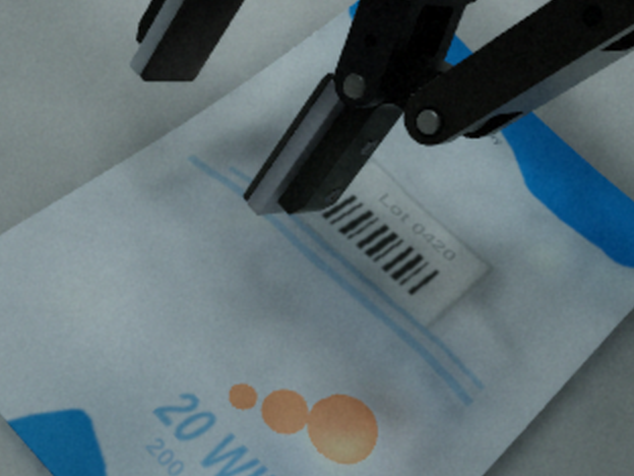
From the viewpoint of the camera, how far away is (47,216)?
0.264 meters

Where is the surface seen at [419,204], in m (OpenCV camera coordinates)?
(0.031, -0.010, 0.299)

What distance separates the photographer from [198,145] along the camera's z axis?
0.958ft

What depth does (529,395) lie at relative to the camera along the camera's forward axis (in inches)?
10.95

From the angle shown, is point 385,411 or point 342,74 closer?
point 342,74

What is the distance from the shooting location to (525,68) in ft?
0.618

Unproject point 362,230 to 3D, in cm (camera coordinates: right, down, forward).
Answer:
(1.3, -0.2, 28.8)

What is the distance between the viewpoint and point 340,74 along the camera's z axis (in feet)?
0.698

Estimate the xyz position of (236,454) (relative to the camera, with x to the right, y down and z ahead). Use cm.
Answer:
(-2.0, 5.4, 24.0)

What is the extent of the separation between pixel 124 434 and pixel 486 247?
0.408ft

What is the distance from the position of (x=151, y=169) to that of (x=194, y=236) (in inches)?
1.11

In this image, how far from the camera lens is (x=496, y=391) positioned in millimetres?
276

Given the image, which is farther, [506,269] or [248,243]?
[506,269]

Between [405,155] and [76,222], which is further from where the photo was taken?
[405,155]

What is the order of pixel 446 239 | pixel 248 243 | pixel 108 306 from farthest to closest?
pixel 446 239 → pixel 248 243 → pixel 108 306

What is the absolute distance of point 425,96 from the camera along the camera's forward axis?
0.660 ft

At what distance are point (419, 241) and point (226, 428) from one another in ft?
0.282

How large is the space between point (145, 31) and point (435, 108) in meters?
0.090

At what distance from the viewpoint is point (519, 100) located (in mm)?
196

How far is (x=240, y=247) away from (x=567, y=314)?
0.099m

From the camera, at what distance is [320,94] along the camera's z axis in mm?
220

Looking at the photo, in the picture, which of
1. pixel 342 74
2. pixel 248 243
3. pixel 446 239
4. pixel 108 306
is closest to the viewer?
pixel 342 74

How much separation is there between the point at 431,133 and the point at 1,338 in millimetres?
121
